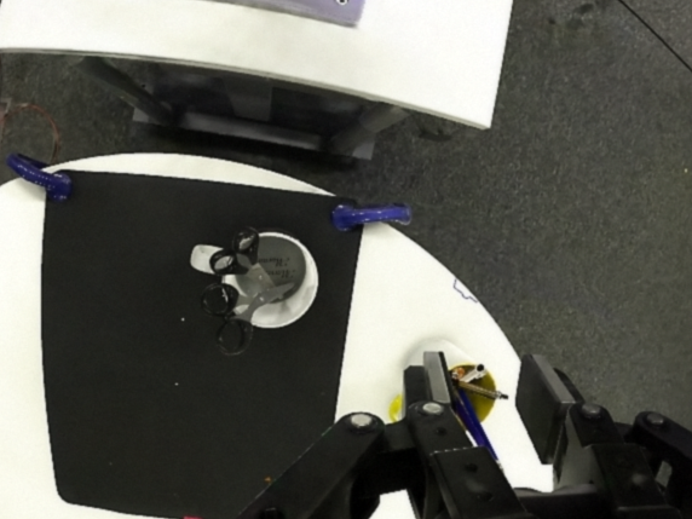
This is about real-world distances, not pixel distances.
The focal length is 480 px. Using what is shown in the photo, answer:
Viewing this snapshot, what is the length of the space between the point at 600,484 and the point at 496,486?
2.4cm

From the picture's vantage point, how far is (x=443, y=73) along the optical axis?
1.705 ft

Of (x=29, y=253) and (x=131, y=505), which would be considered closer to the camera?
(x=29, y=253)

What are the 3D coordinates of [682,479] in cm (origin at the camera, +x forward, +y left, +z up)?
(9.0, -8.3, -5.2)

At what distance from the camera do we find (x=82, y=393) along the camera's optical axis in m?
0.517

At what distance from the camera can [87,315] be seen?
509 millimetres

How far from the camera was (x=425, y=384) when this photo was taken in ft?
0.465

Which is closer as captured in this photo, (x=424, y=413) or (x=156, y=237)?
(x=424, y=413)

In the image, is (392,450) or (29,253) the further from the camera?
(29,253)

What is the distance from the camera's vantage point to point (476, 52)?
522 mm

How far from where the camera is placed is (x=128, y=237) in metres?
0.507

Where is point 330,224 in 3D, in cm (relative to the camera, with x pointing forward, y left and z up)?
(54.2, 1.7, 3.9)

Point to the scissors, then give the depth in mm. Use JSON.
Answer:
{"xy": [260, 299], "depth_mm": 463}

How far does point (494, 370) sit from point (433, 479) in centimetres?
54.2

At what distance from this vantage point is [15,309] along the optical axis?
49.4cm

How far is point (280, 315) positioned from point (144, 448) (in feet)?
0.869

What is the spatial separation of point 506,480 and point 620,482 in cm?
2.4

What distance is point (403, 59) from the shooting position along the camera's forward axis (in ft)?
1.675
